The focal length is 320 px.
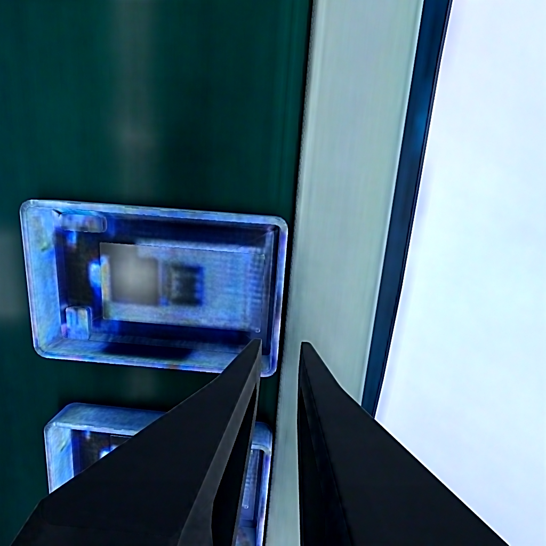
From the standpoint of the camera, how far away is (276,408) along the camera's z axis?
0.564 ft

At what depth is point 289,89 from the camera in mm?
137

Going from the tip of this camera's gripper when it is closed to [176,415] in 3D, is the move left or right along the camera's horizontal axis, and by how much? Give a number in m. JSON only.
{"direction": "left", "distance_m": 0.021}

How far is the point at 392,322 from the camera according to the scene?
154 mm

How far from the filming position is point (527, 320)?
14.8 cm

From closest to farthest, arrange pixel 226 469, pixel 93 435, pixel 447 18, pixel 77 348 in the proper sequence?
pixel 226 469 < pixel 447 18 < pixel 77 348 < pixel 93 435

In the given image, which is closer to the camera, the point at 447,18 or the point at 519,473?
the point at 447,18

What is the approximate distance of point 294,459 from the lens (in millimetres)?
167

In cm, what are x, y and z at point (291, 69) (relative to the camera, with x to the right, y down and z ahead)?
(0.8, -8.6, 13.5)

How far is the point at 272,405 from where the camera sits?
17.1 cm

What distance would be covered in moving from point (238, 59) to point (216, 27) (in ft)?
0.049

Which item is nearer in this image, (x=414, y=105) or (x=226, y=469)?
(x=226, y=469)

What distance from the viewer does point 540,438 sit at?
16.1 cm

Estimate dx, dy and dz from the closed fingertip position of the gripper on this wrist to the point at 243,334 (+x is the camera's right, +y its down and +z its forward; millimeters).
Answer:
(-17, 2, 47)

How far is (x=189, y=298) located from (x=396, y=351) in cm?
10.3

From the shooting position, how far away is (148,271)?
155 mm

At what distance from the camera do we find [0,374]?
17.5cm

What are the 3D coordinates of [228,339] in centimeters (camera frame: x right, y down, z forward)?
(-2.2, 3.3, 16.1)

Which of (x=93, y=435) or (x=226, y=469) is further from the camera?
(x=93, y=435)

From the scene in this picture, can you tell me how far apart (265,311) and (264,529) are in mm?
137

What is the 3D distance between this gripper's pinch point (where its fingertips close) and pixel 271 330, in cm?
4.4

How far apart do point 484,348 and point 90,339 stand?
7.54 inches

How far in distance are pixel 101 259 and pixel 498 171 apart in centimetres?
18.1

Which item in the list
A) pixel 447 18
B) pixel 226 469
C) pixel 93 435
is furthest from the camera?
pixel 93 435

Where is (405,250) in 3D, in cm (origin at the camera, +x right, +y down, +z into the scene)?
(6.0, -1.0, 14.7)

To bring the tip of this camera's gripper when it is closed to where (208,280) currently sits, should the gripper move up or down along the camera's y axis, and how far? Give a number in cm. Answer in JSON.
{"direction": "up", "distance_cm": 2.5}

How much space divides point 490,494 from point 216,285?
0.591 feet
